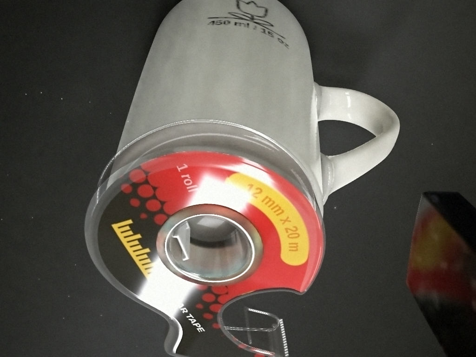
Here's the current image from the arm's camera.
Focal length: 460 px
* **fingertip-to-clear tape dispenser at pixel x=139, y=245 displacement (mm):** 20 to the left, then 23 down, then 20 forward
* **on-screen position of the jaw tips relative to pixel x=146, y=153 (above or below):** below
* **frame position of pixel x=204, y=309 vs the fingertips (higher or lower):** lower
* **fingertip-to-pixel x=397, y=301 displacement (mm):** 130 to the right, then 180 down, then 194 forward
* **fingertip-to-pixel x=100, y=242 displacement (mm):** 31 to the left, then 22 down, then 20 forward
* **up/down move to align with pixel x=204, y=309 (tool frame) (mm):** 50 down
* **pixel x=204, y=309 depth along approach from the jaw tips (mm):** 25
